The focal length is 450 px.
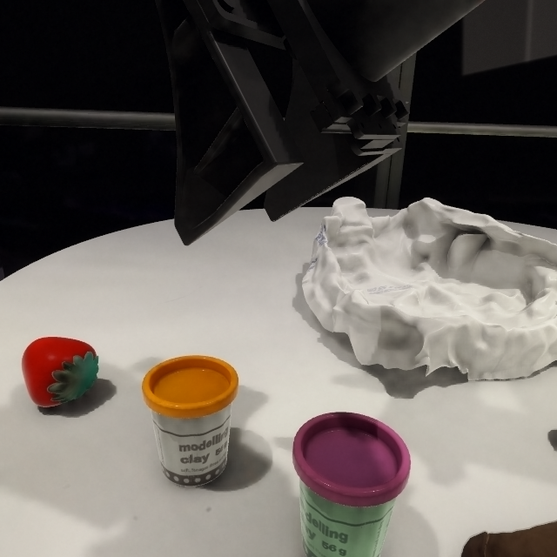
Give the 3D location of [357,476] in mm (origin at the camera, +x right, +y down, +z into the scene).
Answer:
(33, 83, 190)

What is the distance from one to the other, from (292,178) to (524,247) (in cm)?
34.5

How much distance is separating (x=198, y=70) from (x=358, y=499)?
7.04 inches

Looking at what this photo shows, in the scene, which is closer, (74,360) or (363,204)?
(74,360)

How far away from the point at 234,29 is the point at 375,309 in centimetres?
24.2

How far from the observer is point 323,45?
6.40 inches

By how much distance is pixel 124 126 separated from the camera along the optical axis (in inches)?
40.78

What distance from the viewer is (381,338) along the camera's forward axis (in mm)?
355

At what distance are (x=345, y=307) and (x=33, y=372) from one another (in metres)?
0.237

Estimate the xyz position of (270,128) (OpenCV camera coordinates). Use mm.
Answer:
(-3, -53, 160)

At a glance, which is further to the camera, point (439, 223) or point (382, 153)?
point (439, 223)

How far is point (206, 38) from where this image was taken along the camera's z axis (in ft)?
0.510

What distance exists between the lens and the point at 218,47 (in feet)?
0.509

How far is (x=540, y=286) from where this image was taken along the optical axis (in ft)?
1.528

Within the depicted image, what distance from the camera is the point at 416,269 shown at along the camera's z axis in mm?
595

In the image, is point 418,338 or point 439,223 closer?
point 418,338

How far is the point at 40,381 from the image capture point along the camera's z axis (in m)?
0.286
